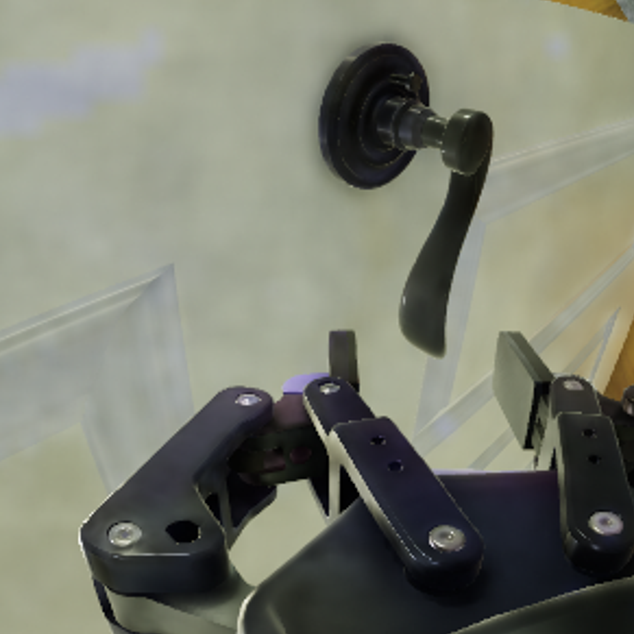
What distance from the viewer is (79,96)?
5.41 inches

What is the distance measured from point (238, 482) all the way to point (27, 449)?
9.9 centimetres

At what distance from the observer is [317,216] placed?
228mm

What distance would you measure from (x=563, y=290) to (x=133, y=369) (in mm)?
464

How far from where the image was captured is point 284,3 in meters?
0.168

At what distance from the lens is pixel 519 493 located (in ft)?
0.295

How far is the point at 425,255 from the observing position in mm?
215

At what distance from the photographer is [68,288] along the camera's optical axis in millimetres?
163

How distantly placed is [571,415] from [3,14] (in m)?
0.167

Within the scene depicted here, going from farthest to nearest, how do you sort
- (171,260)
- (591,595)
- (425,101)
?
(425,101) > (171,260) > (591,595)

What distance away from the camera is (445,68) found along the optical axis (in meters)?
0.242

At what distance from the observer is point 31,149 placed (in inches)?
5.30

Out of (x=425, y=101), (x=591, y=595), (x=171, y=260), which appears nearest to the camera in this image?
(x=591, y=595)

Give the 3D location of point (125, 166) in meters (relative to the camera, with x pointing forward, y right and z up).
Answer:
(0.158, -0.060, 0.046)

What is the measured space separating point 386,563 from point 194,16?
157mm

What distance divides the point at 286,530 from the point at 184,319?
0.191 metres

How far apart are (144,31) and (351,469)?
0.133m

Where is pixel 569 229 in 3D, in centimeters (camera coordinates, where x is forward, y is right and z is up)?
(46.8, 23.6, 8.1)

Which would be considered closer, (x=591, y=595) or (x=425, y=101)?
(x=591, y=595)

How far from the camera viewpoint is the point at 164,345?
20.7cm

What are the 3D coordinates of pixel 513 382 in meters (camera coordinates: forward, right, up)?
(0.150, 0.056, -0.019)
